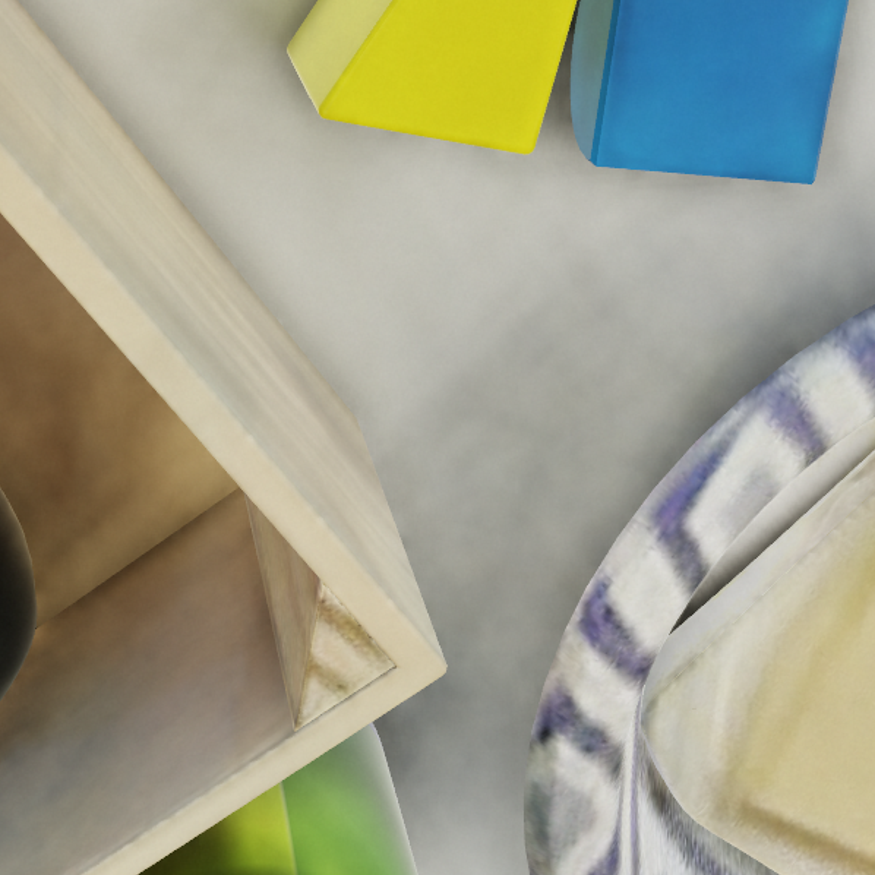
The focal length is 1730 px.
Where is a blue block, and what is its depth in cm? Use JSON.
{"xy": [723, 6], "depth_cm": 20.3}
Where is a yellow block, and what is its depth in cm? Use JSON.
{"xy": [476, 66], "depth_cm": 18.8}
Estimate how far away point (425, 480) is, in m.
0.244
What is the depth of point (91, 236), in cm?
16.2
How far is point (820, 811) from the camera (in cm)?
25.8
